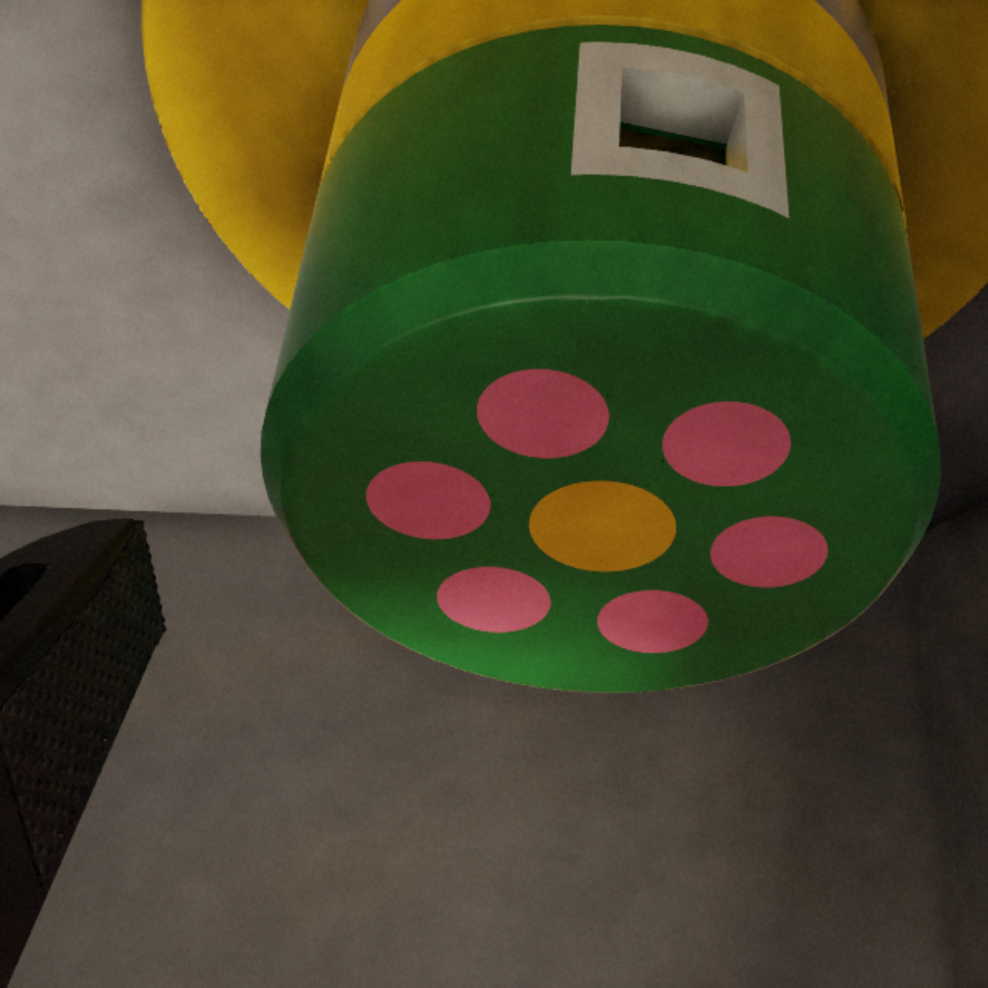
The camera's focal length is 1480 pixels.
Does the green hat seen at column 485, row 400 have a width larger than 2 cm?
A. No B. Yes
B.

